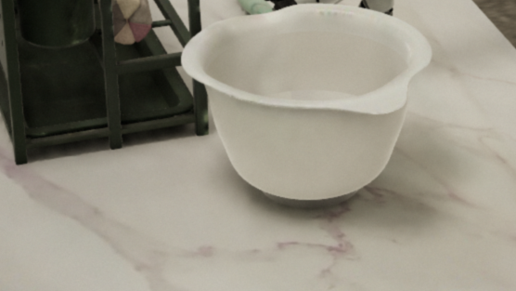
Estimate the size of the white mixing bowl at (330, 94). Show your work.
Physical size ≈ 19.9 cm
Edge pixels: (221, 141), (424, 37)
Size in pixels = √((424 - 221)² + (141 - 37)²) = 228 px
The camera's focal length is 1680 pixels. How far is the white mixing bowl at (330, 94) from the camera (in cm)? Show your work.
Depth = focal length × physical size / size in pixels = 1680 × 19.9 / 228 = 146.6 cm
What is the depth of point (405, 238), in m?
1.413
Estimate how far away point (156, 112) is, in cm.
157.3
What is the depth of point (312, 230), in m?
1.425
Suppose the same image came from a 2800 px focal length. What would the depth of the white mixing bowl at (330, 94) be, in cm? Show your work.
Depth = focal length × physical size / size in pixels = 2800 × 19.9 / 228 = 244.4 cm
